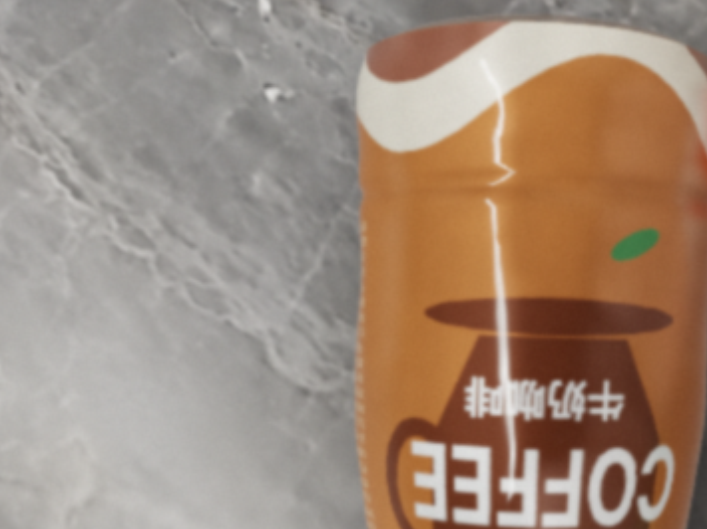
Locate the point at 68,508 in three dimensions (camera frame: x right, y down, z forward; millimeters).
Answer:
(-55, 49, 214)

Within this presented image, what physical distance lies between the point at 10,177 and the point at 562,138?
0.432ft

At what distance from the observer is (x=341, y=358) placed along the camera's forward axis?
0.686ft

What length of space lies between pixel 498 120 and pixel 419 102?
1.3 cm

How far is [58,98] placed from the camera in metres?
0.231

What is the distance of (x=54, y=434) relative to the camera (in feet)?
0.714

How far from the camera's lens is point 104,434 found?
21.6cm

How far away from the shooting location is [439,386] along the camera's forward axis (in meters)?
0.148

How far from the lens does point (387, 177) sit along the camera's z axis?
0.519 feet

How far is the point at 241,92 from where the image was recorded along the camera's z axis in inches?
8.80

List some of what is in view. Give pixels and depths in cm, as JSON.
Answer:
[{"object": "brown plastic bottle", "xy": [506, 438], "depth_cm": 14.3}]

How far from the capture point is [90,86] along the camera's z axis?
23.0 cm

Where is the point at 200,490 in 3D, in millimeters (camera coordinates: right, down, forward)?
(-29, 46, 210)
